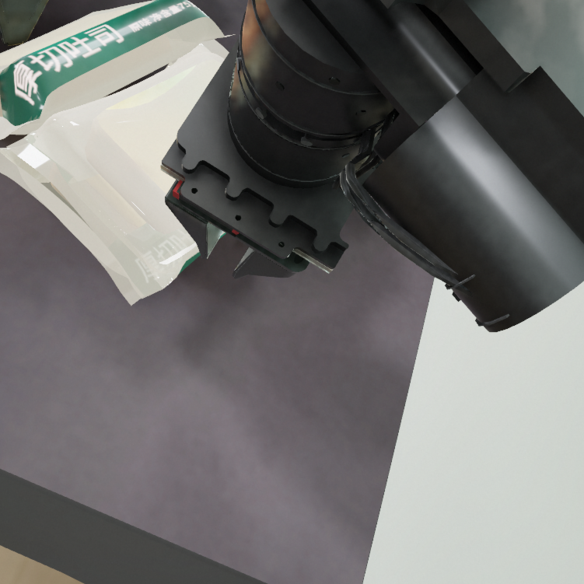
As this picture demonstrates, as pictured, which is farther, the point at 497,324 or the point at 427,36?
the point at 497,324

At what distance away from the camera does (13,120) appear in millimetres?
374

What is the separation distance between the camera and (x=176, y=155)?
11.64 inches

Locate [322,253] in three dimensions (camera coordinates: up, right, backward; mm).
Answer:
(16, 12, -299)

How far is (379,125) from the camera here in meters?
0.248

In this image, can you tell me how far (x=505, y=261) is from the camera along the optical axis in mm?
198

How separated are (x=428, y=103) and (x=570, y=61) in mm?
35

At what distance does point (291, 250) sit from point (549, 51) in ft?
0.452

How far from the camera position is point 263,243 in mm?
296

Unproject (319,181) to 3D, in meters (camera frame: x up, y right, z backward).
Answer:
(0.042, 0.010, -0.290)

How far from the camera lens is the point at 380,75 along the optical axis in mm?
192

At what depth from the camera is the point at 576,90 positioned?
0.180 metres

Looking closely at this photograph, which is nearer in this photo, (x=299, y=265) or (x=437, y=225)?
(x=437, y=225)

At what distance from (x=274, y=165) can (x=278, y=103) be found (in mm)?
48

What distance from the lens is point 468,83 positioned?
0.190 metres

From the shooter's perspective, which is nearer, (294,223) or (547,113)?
(547,113)

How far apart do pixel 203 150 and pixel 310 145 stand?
6.1cm
